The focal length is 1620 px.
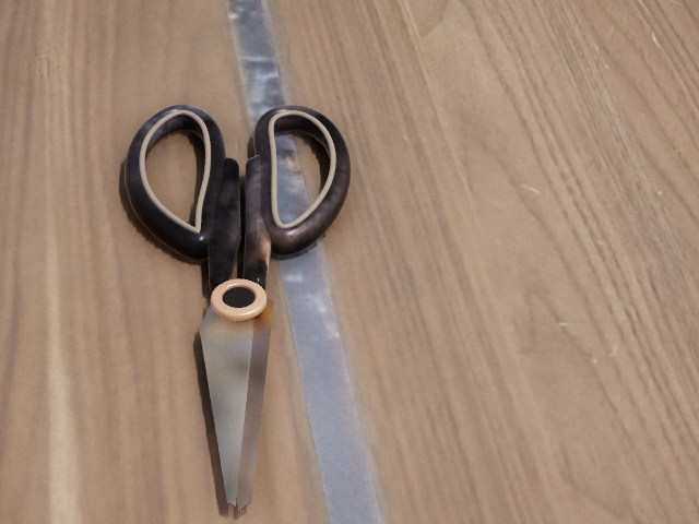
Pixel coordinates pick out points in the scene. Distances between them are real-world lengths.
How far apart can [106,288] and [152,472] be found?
3.85 inches

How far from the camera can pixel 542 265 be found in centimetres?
65.3

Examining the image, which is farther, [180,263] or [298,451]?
[180,263]

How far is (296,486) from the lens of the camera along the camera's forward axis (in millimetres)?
562

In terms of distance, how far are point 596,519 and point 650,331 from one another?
0.099 meters

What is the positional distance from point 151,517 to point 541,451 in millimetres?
140

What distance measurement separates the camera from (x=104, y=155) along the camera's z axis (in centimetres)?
69.8

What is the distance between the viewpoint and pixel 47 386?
594 millimetres

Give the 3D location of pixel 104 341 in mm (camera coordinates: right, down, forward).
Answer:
(-93, 30, 613)

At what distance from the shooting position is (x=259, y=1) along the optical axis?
793mm

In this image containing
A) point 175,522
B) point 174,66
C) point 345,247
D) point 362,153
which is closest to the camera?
point 175,522

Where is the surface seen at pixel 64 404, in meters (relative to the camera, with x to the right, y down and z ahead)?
(-0.104, 0.052, 0.588)

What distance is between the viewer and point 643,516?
0.557 meters

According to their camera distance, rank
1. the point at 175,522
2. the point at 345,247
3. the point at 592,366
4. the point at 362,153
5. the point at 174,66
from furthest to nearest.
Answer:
the point at 174,66
the point at 362,153
the point at 345,247
the point at 592,366
the point at 175,522

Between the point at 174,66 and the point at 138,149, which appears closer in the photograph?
the point at 138,149

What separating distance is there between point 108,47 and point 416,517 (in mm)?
311

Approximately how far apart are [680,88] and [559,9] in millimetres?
82

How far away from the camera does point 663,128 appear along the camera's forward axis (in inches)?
28.58

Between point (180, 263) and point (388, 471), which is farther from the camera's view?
point (180, 263)

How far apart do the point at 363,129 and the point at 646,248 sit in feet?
0.455

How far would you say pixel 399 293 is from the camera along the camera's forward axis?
2.094 ft

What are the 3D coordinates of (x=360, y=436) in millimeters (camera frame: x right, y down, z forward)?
(4, 63, 581)

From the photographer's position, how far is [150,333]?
2.023 feet
